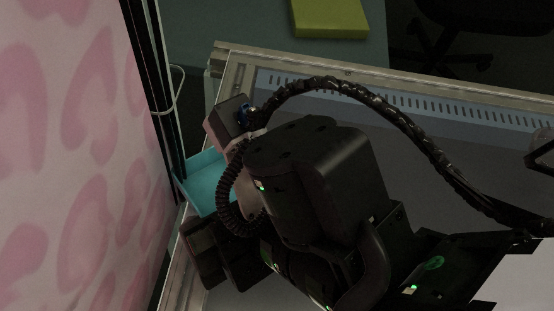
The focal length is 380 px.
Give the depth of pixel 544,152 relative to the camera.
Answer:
45.5 cm.
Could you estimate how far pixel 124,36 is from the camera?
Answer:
24.2 cm.
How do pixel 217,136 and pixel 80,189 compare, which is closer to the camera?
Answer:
Pixel 80,189.
